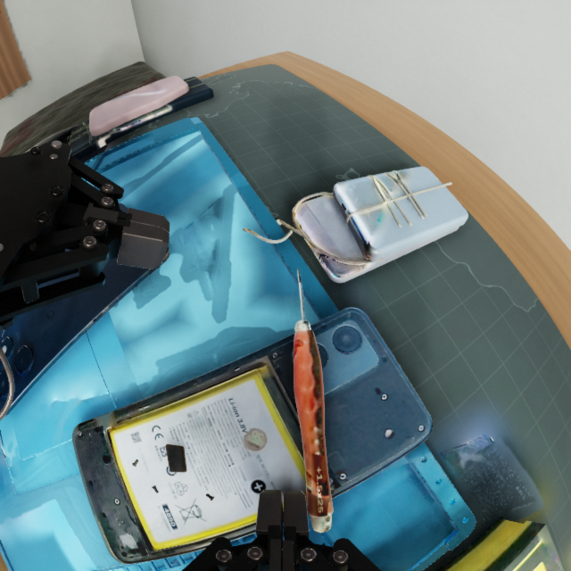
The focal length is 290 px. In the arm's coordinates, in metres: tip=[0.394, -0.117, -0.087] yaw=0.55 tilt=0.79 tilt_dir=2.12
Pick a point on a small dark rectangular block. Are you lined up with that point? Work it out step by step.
Small dark rectangular block: at (178, 462)
Where the gripper would land if lowered vertically: (283, 488)
Offset right in the picture ≈ -0.046 m
Offset up in the picture ≈ 0.009 m
Picture right, in the arm's axes = (cos(yaw), sin(yaw)) = (cos(0.55), sin(0.55)) = (0.853, 0.523)
Picture up, in the arm's axes = (-sin(yaw), cos(yaw)) = (-0.523, 0.853)
Move = offset right × picture right + offset up × picture up = -0.046 × (0.853, 0.523) + 0.009 × (-0.523, 0.853) = (-0.044, -0.016) m
New position = tip + move = (0.394, -0.117) + (-0.044, -0.016) = (0.350, -0.133) m
Distance to move = √((-0.044)² + (-0.016)²) = 0.047 m
Lined up (within 0.02 m)? 0.047 ≥ 0.02, so no
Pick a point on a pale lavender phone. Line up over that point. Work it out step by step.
Pale lavender phone: at (326, 244)
Where the gripper would land if lowered vertically: (283, 488)
Offset right in the picture ≈ 0.025 m
Offset up in the picture ≈ 0.128 m
Picture right, in the arm's axes = (cos(yaw), sin(yaw)) = (cos(0.55), sin(0.55)) = (0.853, 0.523)
Picture up, in the arm's axes = (-sin(yaw), cos(yaw)) = (-0.523, 0.853)
Move = offset right × picture right + offset up × picture up = 0.025 × (0.853, 0.523) + 0.128 × (-0.523, 0.853) = (-0.046, 0.122) m
New position = tip + move = (0.394, -0.117) + (-0.046, 0.122) = (0.348, 0.005) m
Distance to move = √((-0.046)² + 0.122²) = 0.130 m
Lined up to begin with (within 0.02 m)? 0.130 ≥ 0.02, so no
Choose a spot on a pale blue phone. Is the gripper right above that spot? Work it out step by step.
Pale blue phone: at (402, 199)
Where the gripper would land if lowered vertically: (283, 488)
Offset right in the picture ≈ 0.077 m
Offset up in the picture ≈ 0.160 m
Picture right, in the arm's axes = (cos(yaw), sin(yaw)) = (cos(0.55), sin(0.55)) = (0.853, 0.523)
Picture up, in the arm's axes = (-sin(yaw), cos(yaw)) = (-0.523, 0.853)
Move = offset right × picture right + offset up × picture up = 0.077 × (0.853, 0.523) + 0.160 × (-0.523, 0.853) = (-0.018, 0.177) m
New position = tip + move = (0.394, -0.117) + (-0.018, 0.177) = (0.376, 0.060) m
Distance to move = √((-0.018)² + 0.177²) = 0.178 m
Lined up (within 0.02 m)? 0.178 ≥ 0.02, so no
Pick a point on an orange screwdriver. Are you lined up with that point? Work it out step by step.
Orange screwdriver: at (305, 338)
Where the gripper would land if lowered vertically: (283, 488)
Offset right in the picture ≈ 0.009 m
Offset up in the picture ≈ 0.065 m
Picture right, in the arm's axes = (cos(yaw), sin(yaw)) = (cos(0.55), sin(0.55)) = (0.853, 0.523)
Picture up, in the arm's axes = (-sin(yaw), cos(yaw)) = (-0.523, 0.853)
Move = offset right × picture right + offset up × picture up = 0.009 × (0.853, 0.523) + 0.065 × (-0.523, 0.853) = (-0.026, 0.060) m
New position = tip + move = (0.394, -0.117) + (-0.026, 0.060) = (0.368, -0.057) m
Distance to move = √((-0.026)² + 0.060²) = 0.065 m
Lined up (within 0.02 m)? 0.065 ≥ 0.02, so no
